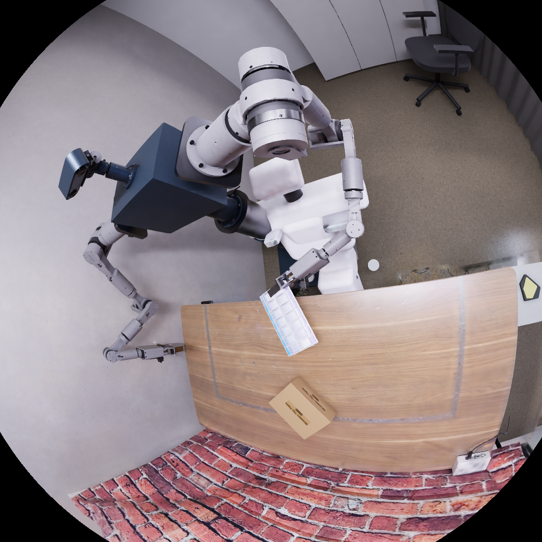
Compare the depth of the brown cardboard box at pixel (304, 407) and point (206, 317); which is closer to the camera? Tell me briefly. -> The brown cardboard box at pixel (304, 407), by the look of it.
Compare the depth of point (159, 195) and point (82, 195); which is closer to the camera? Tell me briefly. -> Point (159, 195), by the look of it.
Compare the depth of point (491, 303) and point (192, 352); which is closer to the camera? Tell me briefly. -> Point (491, 303), by the look of it.
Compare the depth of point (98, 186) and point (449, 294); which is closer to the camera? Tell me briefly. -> Point (449, 294), by the look of it.
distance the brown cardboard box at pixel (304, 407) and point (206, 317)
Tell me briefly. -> approx 61.9 cm
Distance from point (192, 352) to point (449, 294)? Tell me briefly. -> Straight line: 116.8 cm.
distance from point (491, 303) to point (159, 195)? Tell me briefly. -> Roughly 93.9 cm.
